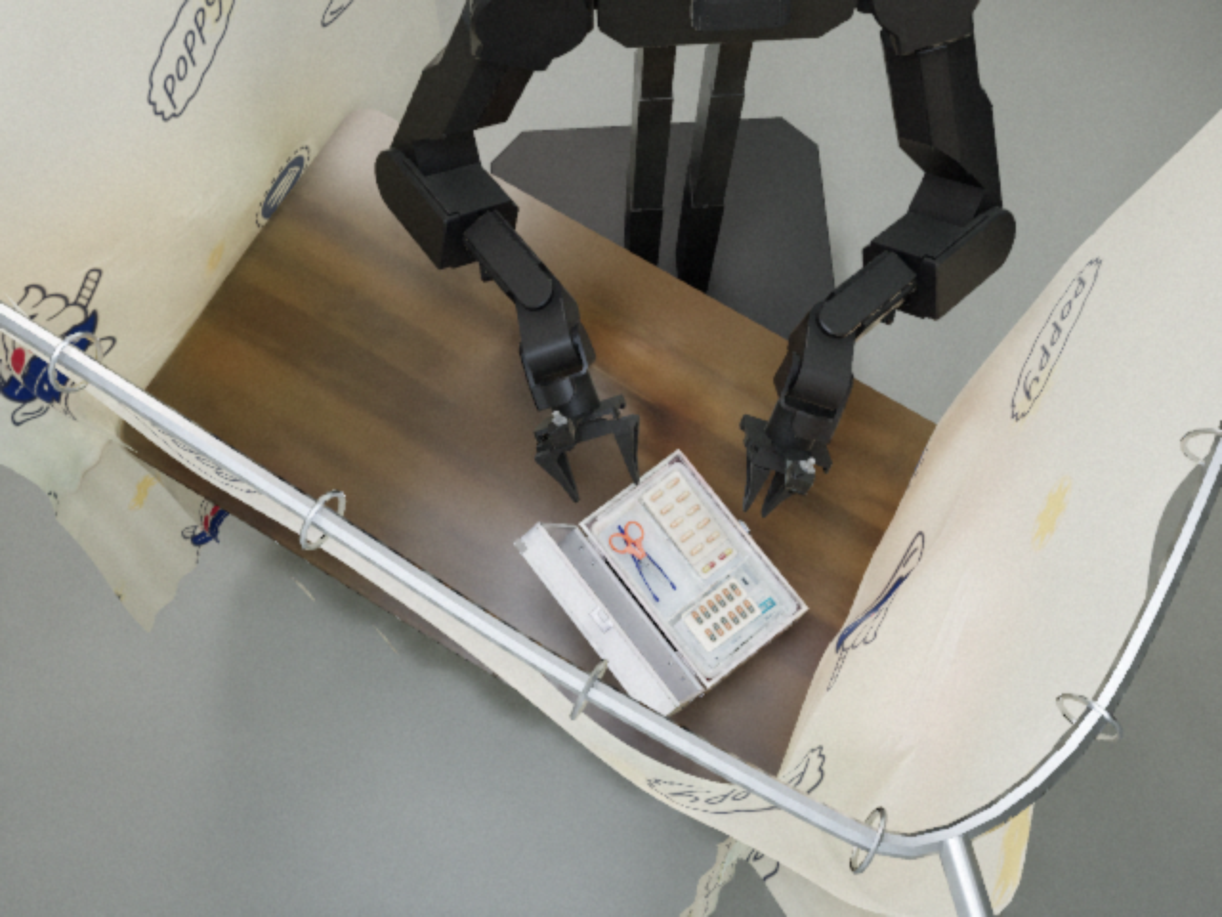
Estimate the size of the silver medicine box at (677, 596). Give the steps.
Physical size ≈ 25.8 cm
Edge pixels: (605, 503), (734, 670)
Size in the image = √((734 - 605)² + (670 - 503)²) = 211 px
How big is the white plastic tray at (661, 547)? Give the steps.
Physical size ≈ 23.8 cm
Edge pixels: (634, 493), (754, 645)
Size in the image = √((754 - 634)² + (645 - 493)²) = 194 px
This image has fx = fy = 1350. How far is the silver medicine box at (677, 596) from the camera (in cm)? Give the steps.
Distance from the camera = focal length × physical size / size in the image = 1350 × 25.8 / 211 = 165.1 cm
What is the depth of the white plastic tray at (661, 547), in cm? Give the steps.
Distance from the camera = focal length × physical size / size in the image = 1350 × 23.8 / 194 = 165.6 cm
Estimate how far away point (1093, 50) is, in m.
2.825
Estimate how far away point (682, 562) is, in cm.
168.2
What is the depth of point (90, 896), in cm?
235.8
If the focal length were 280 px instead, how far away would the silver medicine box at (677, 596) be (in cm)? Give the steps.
Distance from the camera = focal length × physical size / size in the image = 280 × 25.8 / 211 = 34.2 cm
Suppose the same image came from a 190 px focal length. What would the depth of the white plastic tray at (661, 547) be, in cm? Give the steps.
Distance from the camera = focal length × physical size / size in the image = 190 × 23.8 / 194 = 23.3 cm
